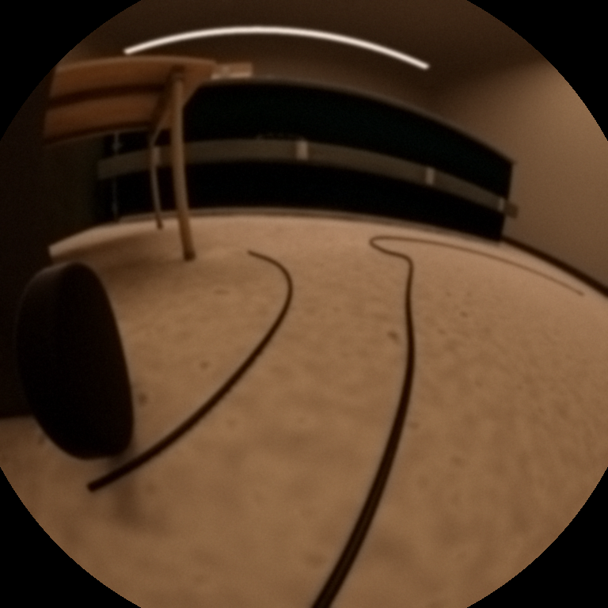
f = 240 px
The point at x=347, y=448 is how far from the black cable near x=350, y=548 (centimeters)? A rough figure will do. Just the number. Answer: 7
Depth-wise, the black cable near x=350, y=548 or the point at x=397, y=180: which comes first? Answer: black cable near x=350, y=548
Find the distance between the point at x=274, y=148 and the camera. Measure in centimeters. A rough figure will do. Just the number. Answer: 103
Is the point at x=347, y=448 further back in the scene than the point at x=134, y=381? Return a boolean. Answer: false
